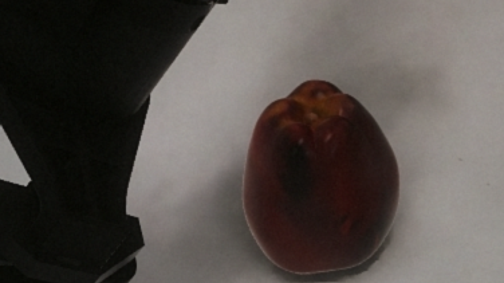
Input: Teleop here, how wide is the dark red fruit at (x=292, y=180) so I can set the jaws in centimetres? A rough figure will do. Just the number.
Output: 7
Input: What's the z-distance of the dark red fruit at (x=292, y=180) from the camera in centimetres? A rough figure will do. Just the number.
Output: 38
